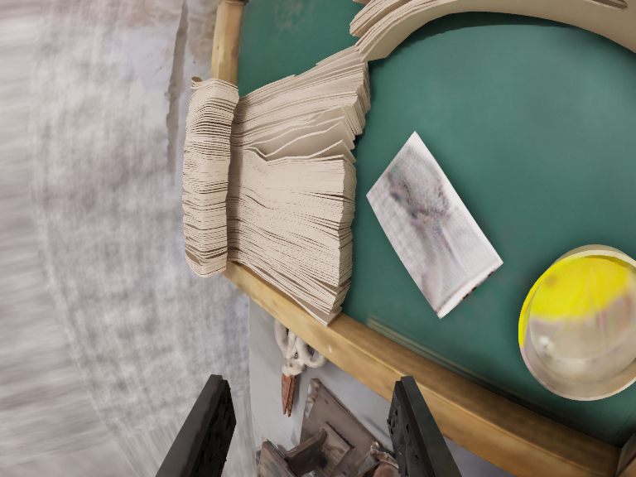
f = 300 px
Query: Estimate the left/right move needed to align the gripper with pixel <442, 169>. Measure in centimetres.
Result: 7.6 to the right
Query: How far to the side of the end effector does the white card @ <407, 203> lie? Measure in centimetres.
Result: 5.8 to the right
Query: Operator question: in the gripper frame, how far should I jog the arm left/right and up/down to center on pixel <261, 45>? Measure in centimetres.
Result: 6.2 to the left and 22.3 up
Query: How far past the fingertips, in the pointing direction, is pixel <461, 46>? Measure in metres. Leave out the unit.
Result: 0.082
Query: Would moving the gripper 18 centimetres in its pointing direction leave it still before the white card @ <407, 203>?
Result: nope
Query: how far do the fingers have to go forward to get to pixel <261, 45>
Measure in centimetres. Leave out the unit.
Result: 25.7
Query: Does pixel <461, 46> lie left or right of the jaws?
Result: right
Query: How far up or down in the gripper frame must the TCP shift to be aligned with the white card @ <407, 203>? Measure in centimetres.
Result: 5.7 up
